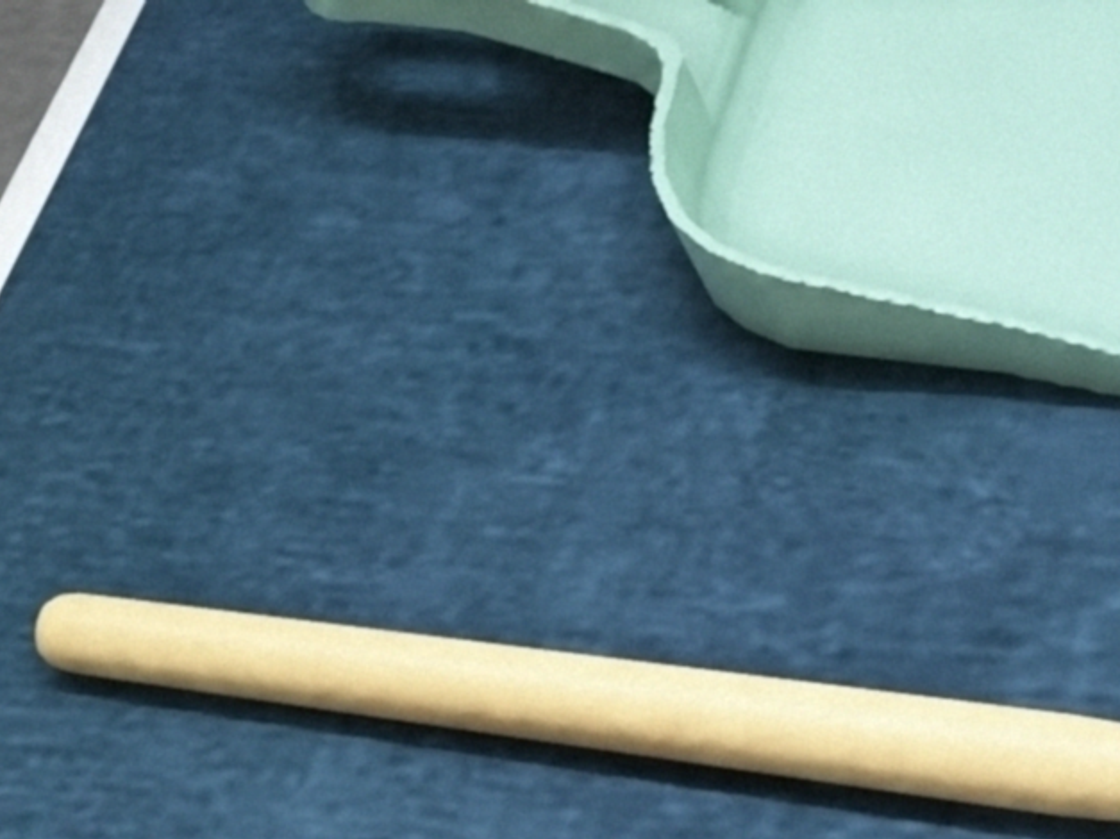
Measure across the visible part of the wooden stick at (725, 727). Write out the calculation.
Real size ≈ 1.6 cm
Edges: (720, 765), (734, 673)
Size in pixels = sqrt((734 - 720)^2 + (765 - 673)^2) = 93 px
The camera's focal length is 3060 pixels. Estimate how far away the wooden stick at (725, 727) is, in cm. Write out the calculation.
Distance = focal length * real size / size in pixels = 3060 * 1.6 / 93 = 52.6 cm
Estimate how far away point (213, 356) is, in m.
0.587
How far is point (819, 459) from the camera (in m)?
0.563
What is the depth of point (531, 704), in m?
0.513
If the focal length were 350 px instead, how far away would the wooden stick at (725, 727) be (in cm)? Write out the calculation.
Distance = focal length * real size / size in pixels = 350 * 1.6 / 93 = 6.0 cm
